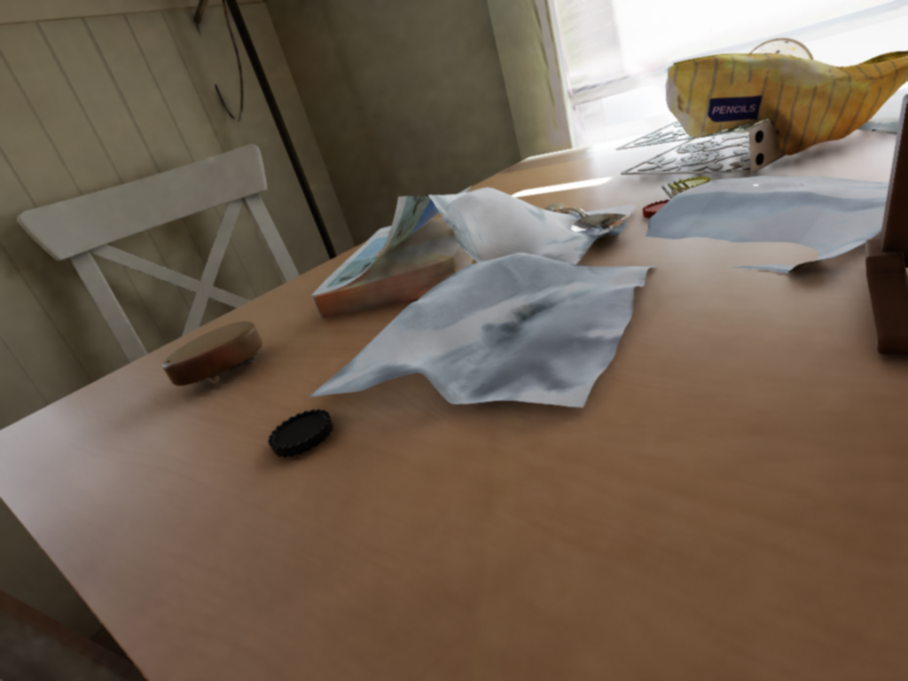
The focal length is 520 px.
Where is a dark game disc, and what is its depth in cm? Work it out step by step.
Location: (293, 439)
Opposite edges: (270, 448), (331, 418)
Span in the image = √((331 - 270)² + (448 - 418)²) = 68 px
True span ≈ 3.2 cm
Distance = focal length · true span / span in the image = 520 · 3.2 / 68 = 24.5 cm
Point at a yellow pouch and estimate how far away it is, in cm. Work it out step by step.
Location: (740, 90)
Opposite edges: (786, 54), (787, 154)
Span in the image = √((787 - 786)² + (154 - 54)²) = 100 px
True span ≈ 8.2 cm
Distance = focal length · true span / span in the image = 520 · 8.2 / 100 = 42.6 cm
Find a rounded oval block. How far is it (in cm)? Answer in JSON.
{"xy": [190, 364], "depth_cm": 36.1}
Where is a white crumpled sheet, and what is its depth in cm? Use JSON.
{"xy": [703, 215], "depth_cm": 38.4}
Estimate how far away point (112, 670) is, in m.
0.33
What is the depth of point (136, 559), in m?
0.22
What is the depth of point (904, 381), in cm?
18.7
